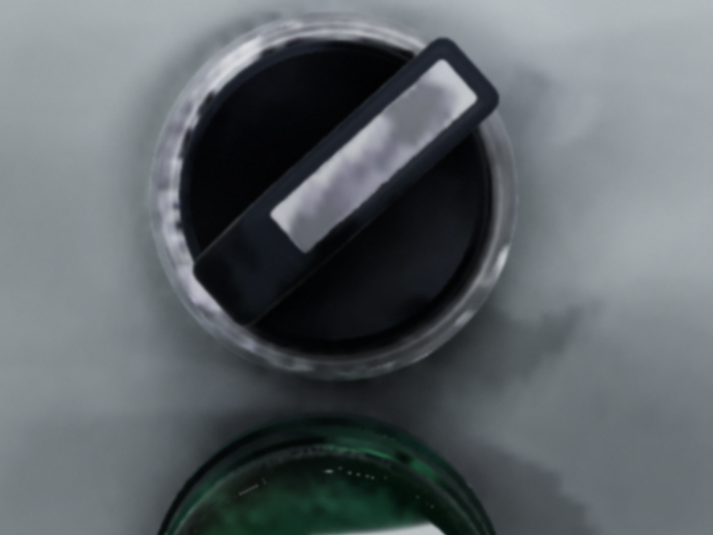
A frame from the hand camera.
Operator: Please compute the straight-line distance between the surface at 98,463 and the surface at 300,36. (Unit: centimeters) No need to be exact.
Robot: 4 centimeters.
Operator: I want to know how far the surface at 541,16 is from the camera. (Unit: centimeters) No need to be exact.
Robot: 11 centimeters.
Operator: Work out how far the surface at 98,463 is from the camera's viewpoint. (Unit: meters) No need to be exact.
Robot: 0.11 meters.
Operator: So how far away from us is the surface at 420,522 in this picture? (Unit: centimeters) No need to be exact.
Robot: 10 centimeters.
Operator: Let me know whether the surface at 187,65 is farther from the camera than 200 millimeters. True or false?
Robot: False.
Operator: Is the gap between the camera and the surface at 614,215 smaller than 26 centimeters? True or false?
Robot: True.
